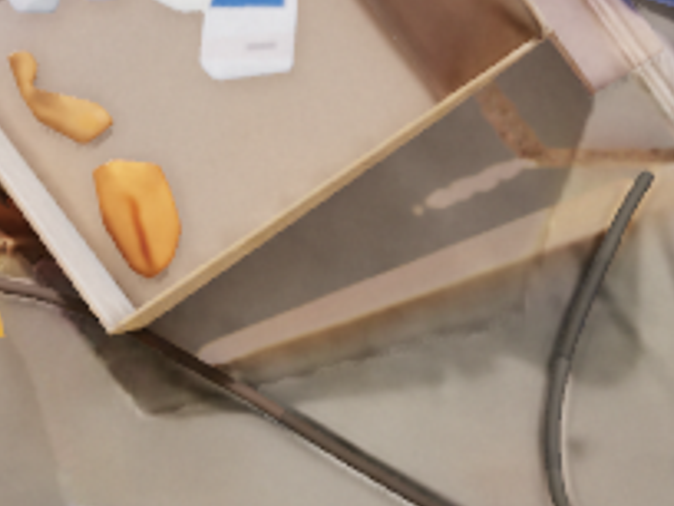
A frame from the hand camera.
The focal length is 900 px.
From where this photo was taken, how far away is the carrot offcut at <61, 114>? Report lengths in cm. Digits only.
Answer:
43.6
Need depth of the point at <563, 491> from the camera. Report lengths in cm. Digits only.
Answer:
46.3
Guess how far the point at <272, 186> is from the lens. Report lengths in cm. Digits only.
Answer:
43.2
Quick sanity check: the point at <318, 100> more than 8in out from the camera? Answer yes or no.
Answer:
yes
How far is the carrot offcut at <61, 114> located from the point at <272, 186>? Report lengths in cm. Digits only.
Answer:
11.0
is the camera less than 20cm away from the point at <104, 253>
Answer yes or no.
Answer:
no
